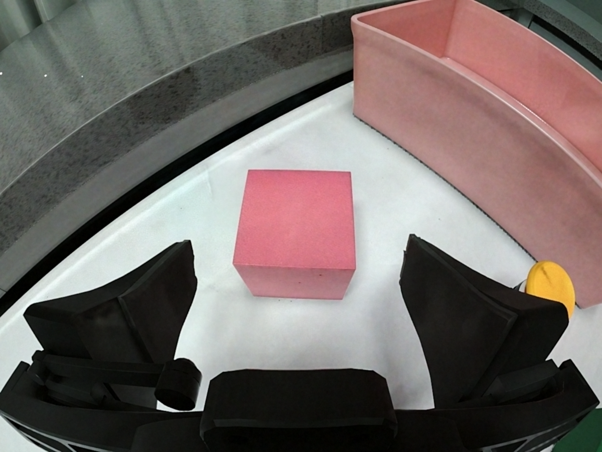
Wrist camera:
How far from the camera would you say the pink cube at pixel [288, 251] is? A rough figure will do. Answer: ~6 inches
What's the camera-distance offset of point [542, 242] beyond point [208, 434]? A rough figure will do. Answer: ~6 inches
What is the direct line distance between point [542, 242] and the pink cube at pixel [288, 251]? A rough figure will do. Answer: ~8 inches
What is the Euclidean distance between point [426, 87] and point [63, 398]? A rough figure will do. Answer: ~10 inches
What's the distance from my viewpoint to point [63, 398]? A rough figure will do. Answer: ~2 inches
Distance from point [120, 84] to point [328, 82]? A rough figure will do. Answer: ~9 inches
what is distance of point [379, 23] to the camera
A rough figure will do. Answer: ~8 inches
